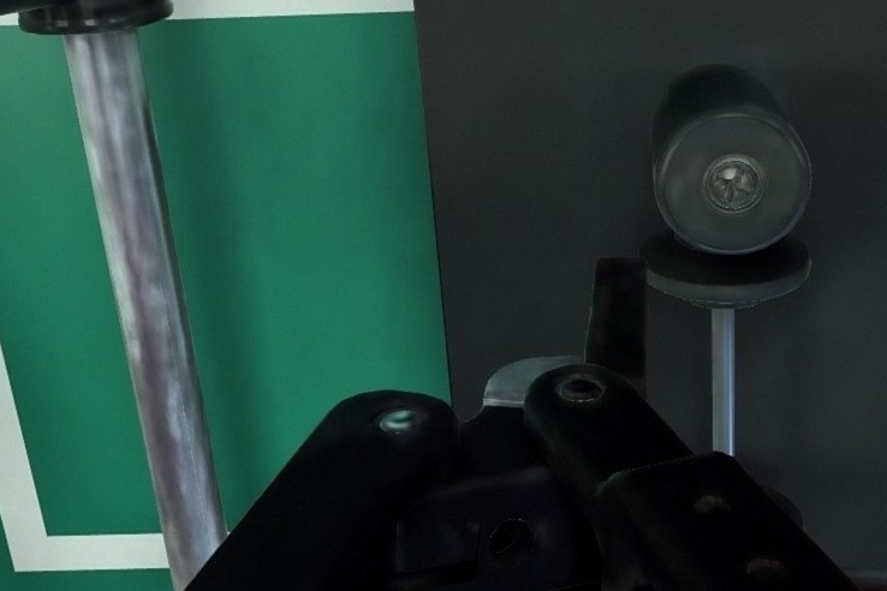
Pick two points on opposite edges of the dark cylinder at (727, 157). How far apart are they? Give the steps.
True span ≈ 2.5 cm
Edges: (656, 199), (789, 122)
Apparent span = √((789 − 656)² + (199 − 122)²) = 154 px
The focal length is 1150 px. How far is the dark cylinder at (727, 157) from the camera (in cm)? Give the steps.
Depth = focal length × true span ÷ apparent span = 1150 × 2.5 ÷ 154 = 18.7 cm
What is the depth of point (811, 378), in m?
0.241
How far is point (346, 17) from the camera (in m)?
0.332
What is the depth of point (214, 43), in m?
0.335
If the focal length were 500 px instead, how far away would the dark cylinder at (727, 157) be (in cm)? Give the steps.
Depth = focal length × true span ÷ apparent span = 500 × 2.5 ÷ 154 = 8.1 cm
